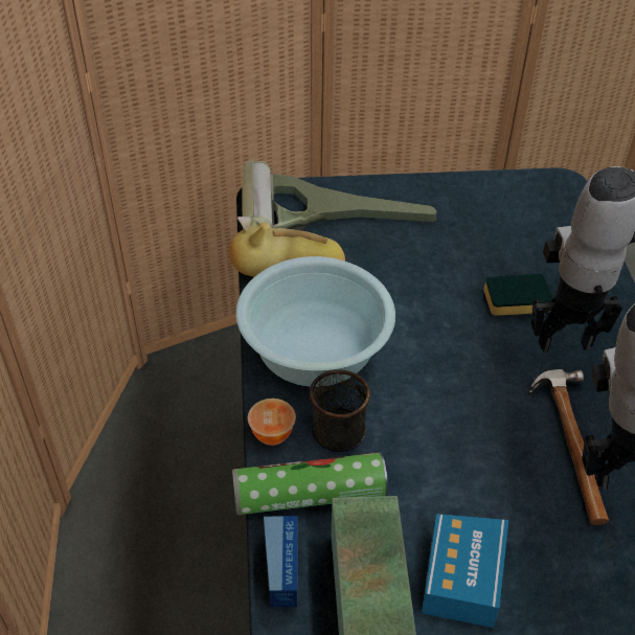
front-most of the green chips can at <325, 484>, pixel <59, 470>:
green chips can at <325, 484>
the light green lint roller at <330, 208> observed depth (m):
1.89
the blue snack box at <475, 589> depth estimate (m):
1.27
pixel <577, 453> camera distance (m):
1.47
